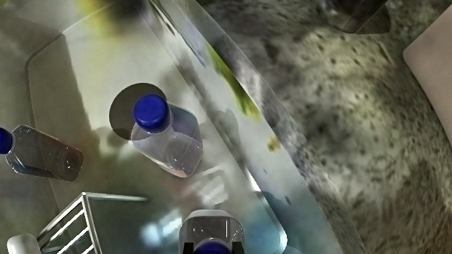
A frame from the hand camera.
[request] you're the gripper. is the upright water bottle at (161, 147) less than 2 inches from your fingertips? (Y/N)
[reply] N
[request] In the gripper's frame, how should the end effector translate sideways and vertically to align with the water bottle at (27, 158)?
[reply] left: 9.1 inches and up: 2.6 inches
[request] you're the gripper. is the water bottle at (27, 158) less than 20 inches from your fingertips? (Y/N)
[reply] Y
